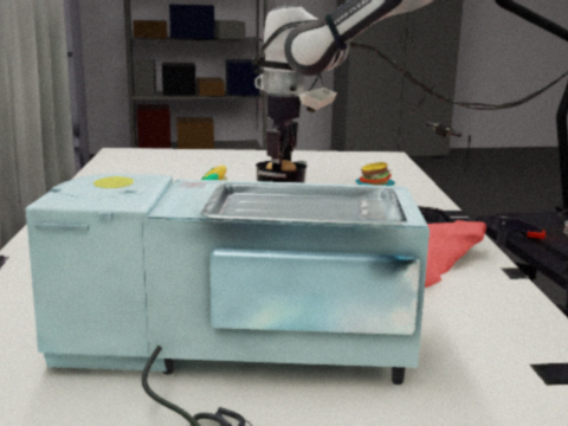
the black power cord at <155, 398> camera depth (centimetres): 71.5
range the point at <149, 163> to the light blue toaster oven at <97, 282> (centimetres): 112.2
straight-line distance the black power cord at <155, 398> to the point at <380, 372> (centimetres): 28.2
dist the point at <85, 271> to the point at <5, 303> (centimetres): 30.7
